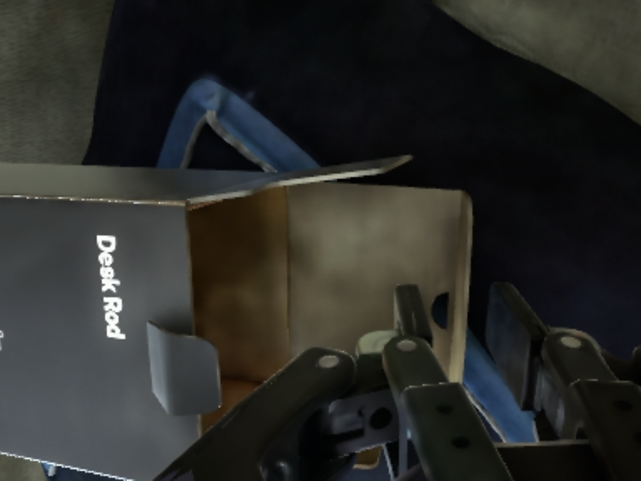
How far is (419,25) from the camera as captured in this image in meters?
0.237

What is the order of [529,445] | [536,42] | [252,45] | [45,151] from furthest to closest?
1. [45,151]
2. [536,42]
3. [252,45]
4. [529,445]

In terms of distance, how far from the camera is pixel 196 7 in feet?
0.811

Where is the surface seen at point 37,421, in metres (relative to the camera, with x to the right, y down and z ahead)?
(-0.088, 0.056, 0.173)

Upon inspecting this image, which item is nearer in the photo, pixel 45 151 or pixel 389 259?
pixel 389 259

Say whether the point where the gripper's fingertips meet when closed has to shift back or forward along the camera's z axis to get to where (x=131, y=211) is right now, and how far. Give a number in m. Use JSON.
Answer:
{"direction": "back", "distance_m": 0.024}

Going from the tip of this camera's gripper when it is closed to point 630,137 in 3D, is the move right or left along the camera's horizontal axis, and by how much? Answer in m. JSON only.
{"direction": "right", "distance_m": 0.091}

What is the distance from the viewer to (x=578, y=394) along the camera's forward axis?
3.78 inches

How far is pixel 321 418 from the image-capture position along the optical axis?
0.381 feet

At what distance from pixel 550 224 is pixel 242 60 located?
0.144 m

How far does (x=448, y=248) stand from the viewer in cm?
17.5

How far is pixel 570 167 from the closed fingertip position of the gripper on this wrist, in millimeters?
90

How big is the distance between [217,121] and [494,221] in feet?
0.401

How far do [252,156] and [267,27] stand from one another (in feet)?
0.197

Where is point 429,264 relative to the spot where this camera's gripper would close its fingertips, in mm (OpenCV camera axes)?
(-4, -15, 12)

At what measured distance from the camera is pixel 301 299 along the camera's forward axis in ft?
0.675

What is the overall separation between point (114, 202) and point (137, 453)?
0.075 m

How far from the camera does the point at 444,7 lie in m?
0.283

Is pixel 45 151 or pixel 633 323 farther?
pixel 45 151

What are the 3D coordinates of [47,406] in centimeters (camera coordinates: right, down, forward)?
(-8.3, 5.1, 17.0)

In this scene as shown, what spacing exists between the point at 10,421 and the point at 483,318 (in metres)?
0.165

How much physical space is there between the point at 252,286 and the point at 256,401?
109 millimetres

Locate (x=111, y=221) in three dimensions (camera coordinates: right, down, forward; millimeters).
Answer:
(-55, -5, 146)

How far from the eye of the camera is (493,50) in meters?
0.231

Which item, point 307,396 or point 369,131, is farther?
point 369,131

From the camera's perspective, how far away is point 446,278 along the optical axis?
0.582 ft

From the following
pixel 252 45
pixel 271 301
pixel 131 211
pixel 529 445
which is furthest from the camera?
pixel 252 45
